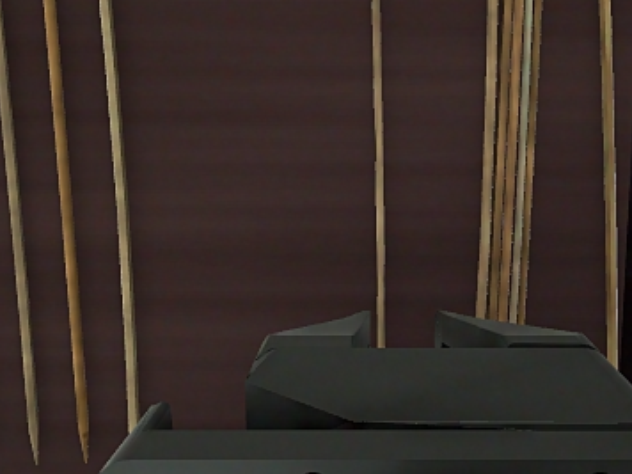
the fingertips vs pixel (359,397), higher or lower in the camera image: higher
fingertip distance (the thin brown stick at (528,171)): 8.0 centimetres
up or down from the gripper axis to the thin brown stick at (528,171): up
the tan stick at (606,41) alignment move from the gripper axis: right by 8.0 centimetres, up by 10.6 centimetres
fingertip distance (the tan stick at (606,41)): 13.6 centimetres
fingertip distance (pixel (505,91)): 10.0 centimetres
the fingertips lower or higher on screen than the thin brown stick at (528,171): lower
